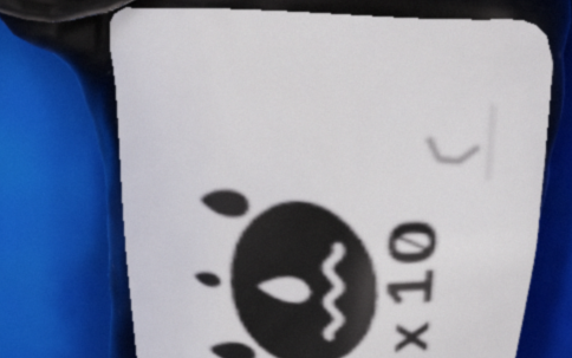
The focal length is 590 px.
(1) Tell me the distance from the viewpoint to pixel (x=316, y=154). Answer in m. Just the number.
Solution: 0.066
(2) What is the distance between the camera and pixel (x=306, y=20) in m? Just the number.
Solution: 0.063
(3) Could you check if pixel (x=417, y=200) is closer to the camera than 0.1m? Reply YES or NO.
Solution: YES
(4) Estimate, in the real 3D scene, the distance from pixel (x=417, y=200) to pixel (x=117, y=186). Answer in m. Just the number.
Solution: 0.041
(5) Range to pixel (x=398, y=221) in m? Just the number.
Solution: 0.068
(6) Work out how far pixel (x=479, y=213) is from the camera's viewpoint. Answer in m. Just the number.
Solution: 0.068
(7) Compute the depth of pixel (x=117, y=186) in camera coordinates. Answer in m. Just the number.
Solution: 0.082
